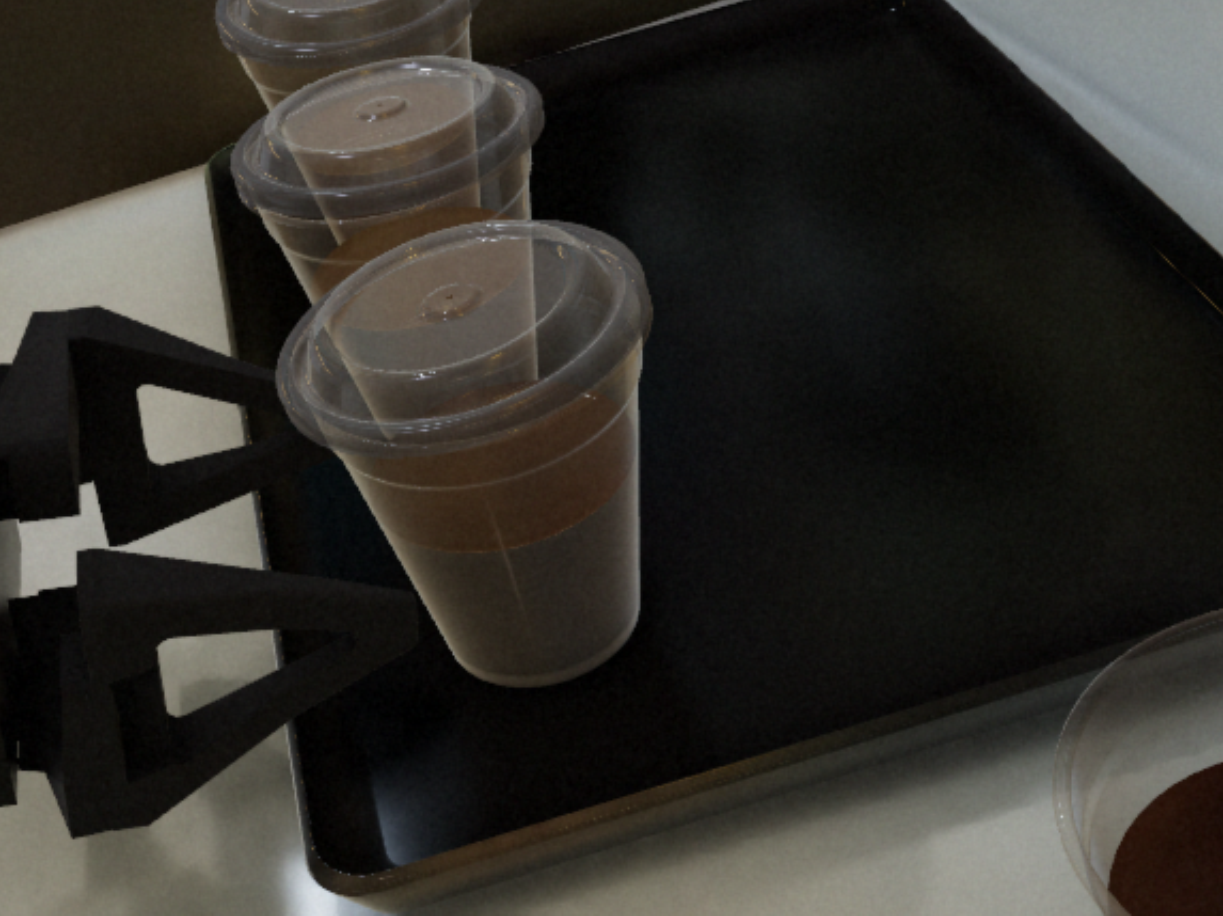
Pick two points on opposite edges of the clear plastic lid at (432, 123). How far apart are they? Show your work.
Physical size ≈ 9.3 cm
Edges: (232, 174), (541, 96)
Size in pixels = √((541 - 232)² + (174 - 96)²) = 319 px
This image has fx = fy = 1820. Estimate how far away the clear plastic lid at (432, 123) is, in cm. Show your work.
Depth = focal length × physical size / size in pixels = 1820 × 9.3 / 319 = 53.1 cm
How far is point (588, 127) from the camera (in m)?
0.731
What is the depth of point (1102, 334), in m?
0.558
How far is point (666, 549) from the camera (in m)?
0.518
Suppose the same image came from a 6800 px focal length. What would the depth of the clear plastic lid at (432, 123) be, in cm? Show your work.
Depth = focal length × physical size / size in pixels = 6800 × 9.3 / 319 = 198.2 cm
